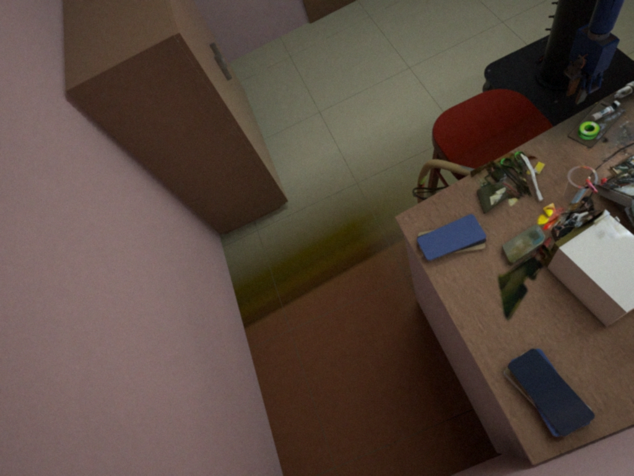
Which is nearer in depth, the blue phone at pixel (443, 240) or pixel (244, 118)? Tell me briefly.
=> the blue phone at pixel (443, 240)
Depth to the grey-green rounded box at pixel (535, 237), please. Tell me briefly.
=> Somewhere near 1.03 metres.
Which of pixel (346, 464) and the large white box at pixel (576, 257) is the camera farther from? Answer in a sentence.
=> It would be pixel (346, 464).
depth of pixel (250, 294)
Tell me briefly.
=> Somewhere near 2.05 metres.
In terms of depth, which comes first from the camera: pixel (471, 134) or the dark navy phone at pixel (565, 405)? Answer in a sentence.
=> The dark navy phone at pixel (565, 405) is closer.
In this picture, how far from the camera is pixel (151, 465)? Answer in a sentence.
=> I'd estimate 0.96 metres.
